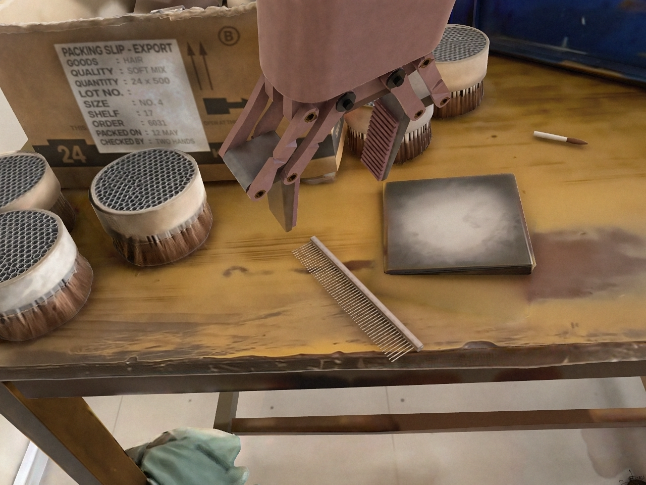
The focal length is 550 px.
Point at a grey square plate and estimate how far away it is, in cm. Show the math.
Location: (418, 225)
Edges: (383, 225), (526, 223)
Size in the image = √((526 − 383)² + (225 − 223)²) = 143 px
Physical size ≈ 10.7 cm
Depth = focal length × physical size / size in the image = 550 × 10.7 / 143 = 41.2 cm
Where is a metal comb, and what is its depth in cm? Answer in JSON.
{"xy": [405, 331], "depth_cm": 35.7}
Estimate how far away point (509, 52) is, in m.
0.607
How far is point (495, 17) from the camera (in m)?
0.604
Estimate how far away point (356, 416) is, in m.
1.032
